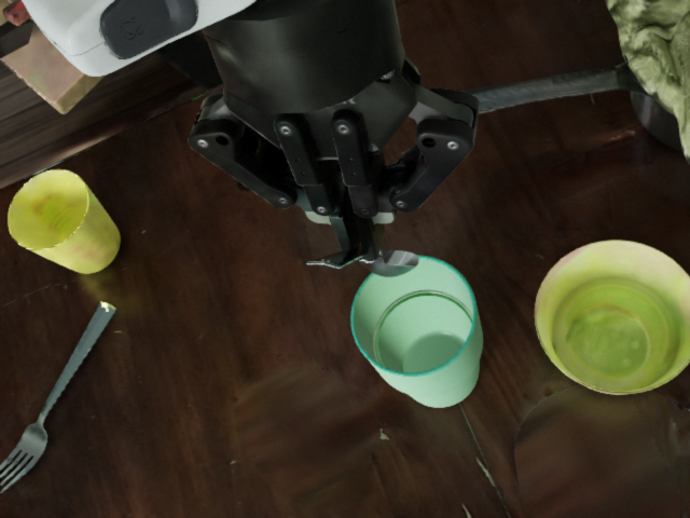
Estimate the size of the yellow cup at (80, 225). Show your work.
Physical size ≈ 10.0 cm
Edges: (15, 194), (119, 244)
Apparent size = √((119 - 15)² + (244 - 194)²) = 115 px
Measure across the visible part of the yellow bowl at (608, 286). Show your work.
Physical size ≈ 11.8 cm
Edges: (612, 239), (612, 393)
Apparent size = 393 - 239 = 154 px
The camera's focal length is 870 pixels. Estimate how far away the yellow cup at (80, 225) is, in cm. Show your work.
Distance = focal length × physical size / apparent size = 870 × 10.0 / 115 = 75.7 cm
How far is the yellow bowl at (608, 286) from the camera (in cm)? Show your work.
Distance = focal length × physical size / apparent size = 870 × 11.8 / 154 = 66.7 cm
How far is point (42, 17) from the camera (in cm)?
26.8
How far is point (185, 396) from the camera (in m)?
0.747
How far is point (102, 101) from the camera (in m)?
1.862
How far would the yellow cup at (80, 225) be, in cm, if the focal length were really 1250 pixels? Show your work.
Distance = focal length × physical size / apparent size = 1250 × 10.0 / 115 = 108.7 cm
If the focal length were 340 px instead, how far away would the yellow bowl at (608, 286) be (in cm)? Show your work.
Distance = focal length × physical size / apparent size = 340 × 11.8 / 154 = 26.1 cm
